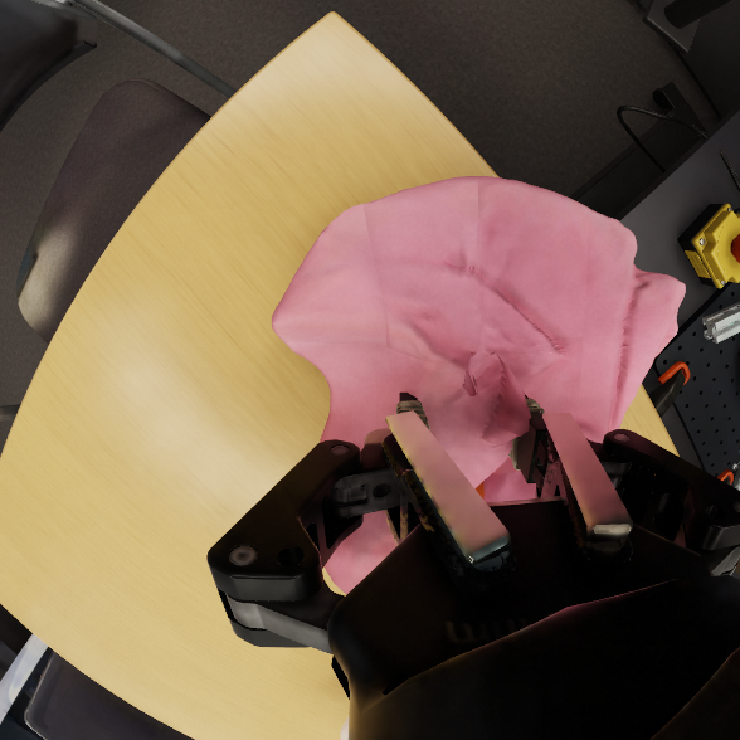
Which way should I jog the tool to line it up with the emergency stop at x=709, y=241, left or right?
right
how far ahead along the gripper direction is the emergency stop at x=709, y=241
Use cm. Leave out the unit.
19.2
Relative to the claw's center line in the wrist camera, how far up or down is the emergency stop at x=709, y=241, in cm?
8.8 up
